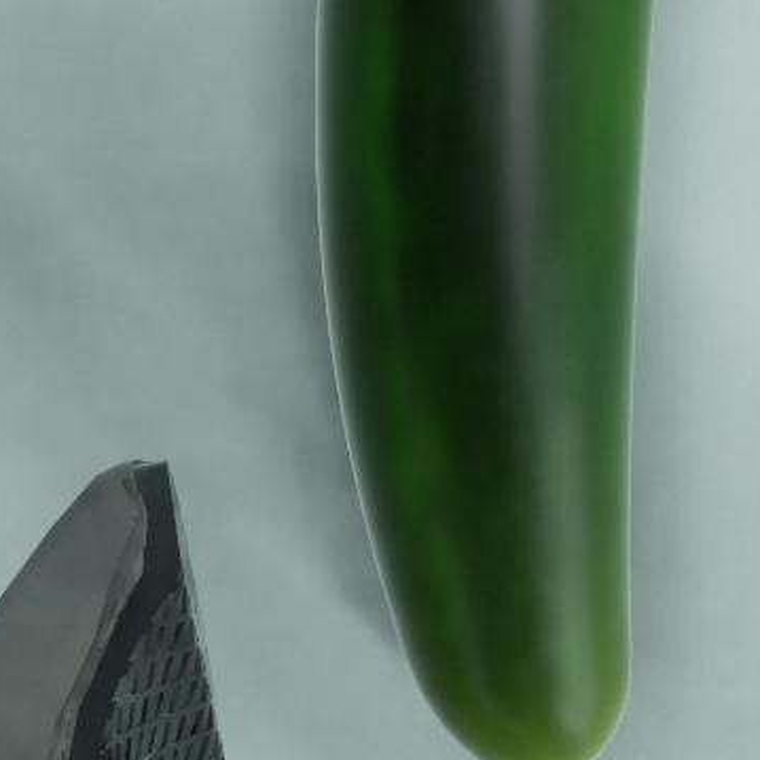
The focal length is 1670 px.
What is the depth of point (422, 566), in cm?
19.0
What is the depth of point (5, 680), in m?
0.10
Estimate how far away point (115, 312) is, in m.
0.22
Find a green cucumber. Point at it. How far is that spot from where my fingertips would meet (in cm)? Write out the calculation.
Where the fingertips would meet: pixel (587, 478), depth ~ 13.2 cm
Green cucumber: pixel (523, 327), depth ~ 17.6 cm
Forward = object depth - fingertip depth = 17.6 - 13.2 = 4.4 cm
Right of the fingertips ~ -0.7 cm
Down from the fingertips ~ -1.4 cm
Total distance = sqrt(forward**2 + right**2 + down**2) = sqrt(4.4**2 + (-0.7)**2 + (-1.4)**2) = 4.7 cm
